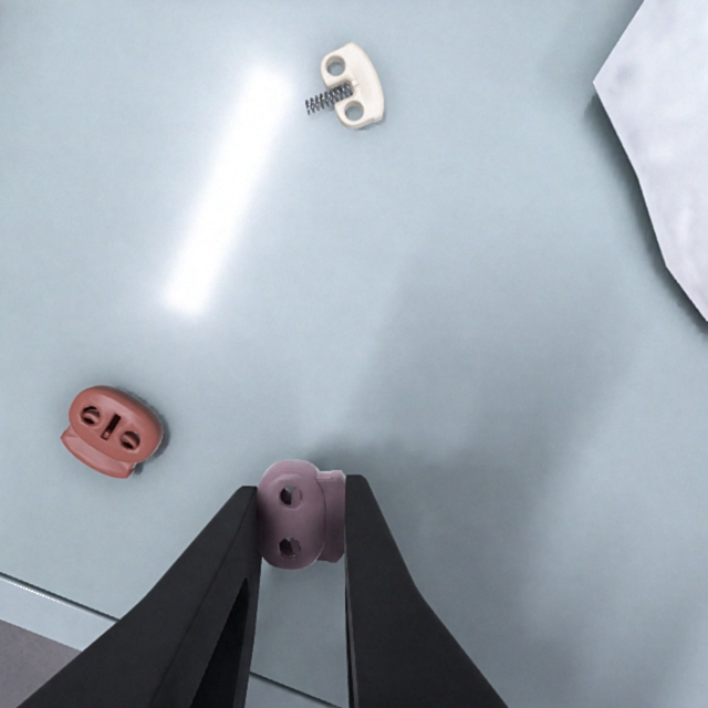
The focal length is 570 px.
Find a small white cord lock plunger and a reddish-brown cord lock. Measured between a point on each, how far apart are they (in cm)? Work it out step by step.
Small white cord lock plunger: at (361, 85), depth ≈ 11.3 cm
Reddish-brown cord lock: at (113, 426), depth ≈ 12.3 cm
Gap in the image plane ≈ 8.7 cm
Depth gap = 12.3 − 11.3 = 1.0 cm
Distance = √(gap in the image plane² + depth gap²) = √(8.7² + 1.0²) = 8.8 cm
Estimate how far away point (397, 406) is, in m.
0.124
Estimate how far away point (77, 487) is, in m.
0.126
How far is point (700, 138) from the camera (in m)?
0.113
